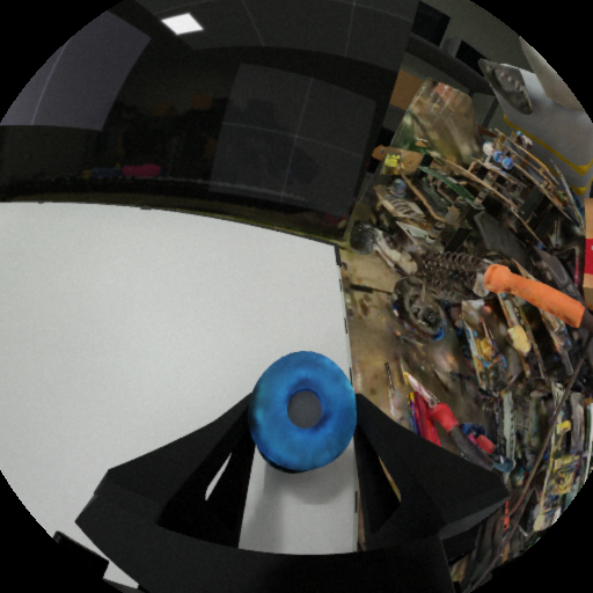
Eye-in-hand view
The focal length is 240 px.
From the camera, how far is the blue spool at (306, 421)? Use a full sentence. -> The picture puts the blue spool at (306, 421) at a depth of 9.0 cm.
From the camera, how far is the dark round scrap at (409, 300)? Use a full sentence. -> The picture puts the dark round scrap at (409, 300) at a depth of 29.0 cm.
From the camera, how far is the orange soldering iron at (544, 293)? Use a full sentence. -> The picture puts the orange soldering iron at (544, 293) at a depth of 11.6 cm.
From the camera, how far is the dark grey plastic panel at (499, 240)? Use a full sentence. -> The picture puts the dark grey plastic panel at (499, 240) at a depth of 22.2 cm.
